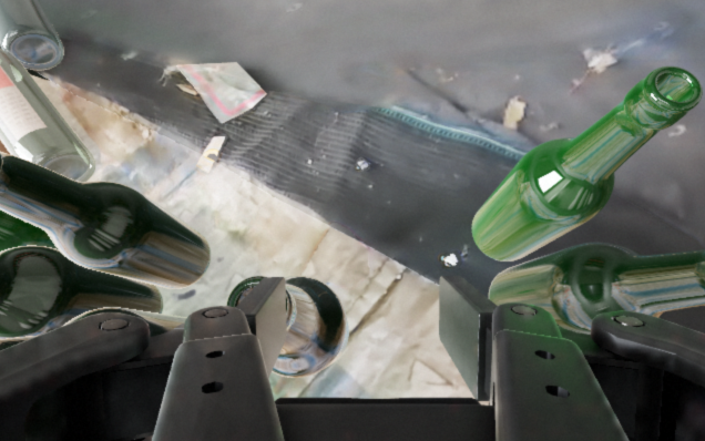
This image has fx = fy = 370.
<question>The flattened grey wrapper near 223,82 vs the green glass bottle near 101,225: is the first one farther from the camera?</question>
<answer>Yes</answer>
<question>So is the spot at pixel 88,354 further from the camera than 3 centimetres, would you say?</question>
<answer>Yes</answer>
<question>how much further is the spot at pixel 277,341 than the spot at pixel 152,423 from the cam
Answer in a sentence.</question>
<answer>Relative to the spot at pixel 152,423, the spot at pixel 277,341 is further back by 4.0 centimetres.</answer>
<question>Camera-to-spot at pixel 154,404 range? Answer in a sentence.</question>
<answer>Judging by eye, the spot at pixel 154,404 is 7.1 centimetres from the camera.</answer>
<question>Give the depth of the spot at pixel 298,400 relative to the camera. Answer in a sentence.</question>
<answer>Relative to the camera, the spot at pixel 298,400 sits at a depth of 5.2 centimetres.</answer>
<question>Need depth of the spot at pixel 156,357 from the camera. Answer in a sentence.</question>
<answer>Along the camera's viewing axis, the spot at pixel 156,357 is 7.1 centimetres out.</answer>
